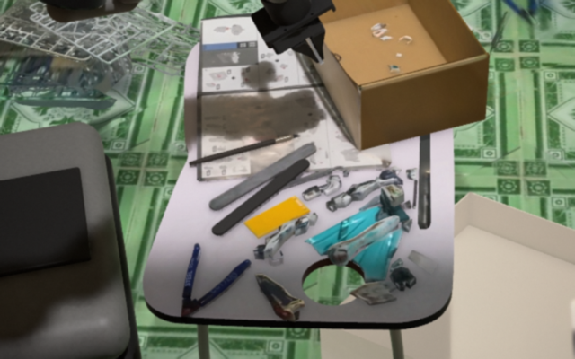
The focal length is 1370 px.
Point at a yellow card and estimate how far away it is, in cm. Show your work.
Location: (262, 223)
Edges: (250, 231), (303, 203)
Size in the image = √((303 - 250)² + (231 - 203)²) = 60 px
Physical size ≈ 8.5 cm
Depth = focal length × physical size / size in the image = 1370 × 8.5 / 60 = 194.1 cm
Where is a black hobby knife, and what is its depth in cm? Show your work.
Location: (224, 154)
Edges: (188, 164), (298, 135)
Size in the image = √((298 - 188)² + (164 - 135)²) = 114 px
Physical size ≈ 16.3 cm
Depth = focal length × physical size / size in the image = 1370 × 16.3 / 114 = 195.9 cm
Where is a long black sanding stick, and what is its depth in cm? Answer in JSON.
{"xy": [226, 221], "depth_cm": 184.9}
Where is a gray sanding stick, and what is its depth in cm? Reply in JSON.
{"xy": [304, 153], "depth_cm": 193.6}
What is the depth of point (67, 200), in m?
2.062
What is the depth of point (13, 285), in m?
1.953
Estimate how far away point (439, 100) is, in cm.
192.0
